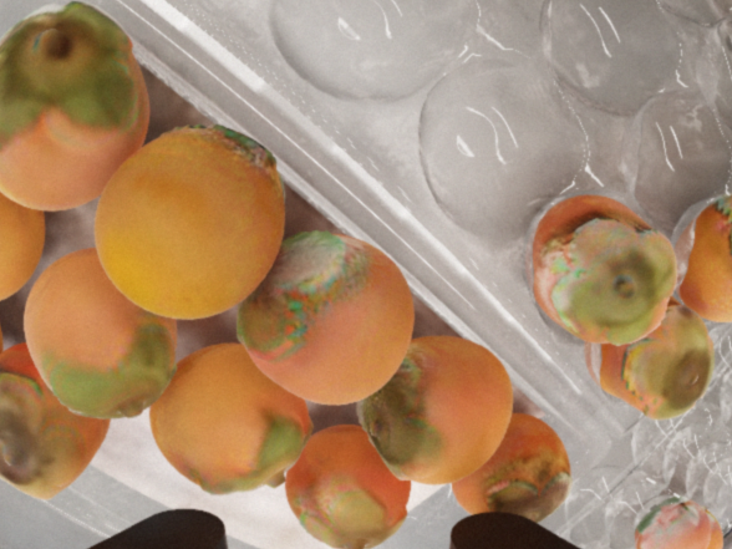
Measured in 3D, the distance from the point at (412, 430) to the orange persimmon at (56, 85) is 10.6 cm.
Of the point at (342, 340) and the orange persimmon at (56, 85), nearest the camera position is the orange persimmon at (56, 85).
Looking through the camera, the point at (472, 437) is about 10.8 cm away.
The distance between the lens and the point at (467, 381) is 11.1 cm.
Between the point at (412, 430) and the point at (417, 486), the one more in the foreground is the point at (412, 430).
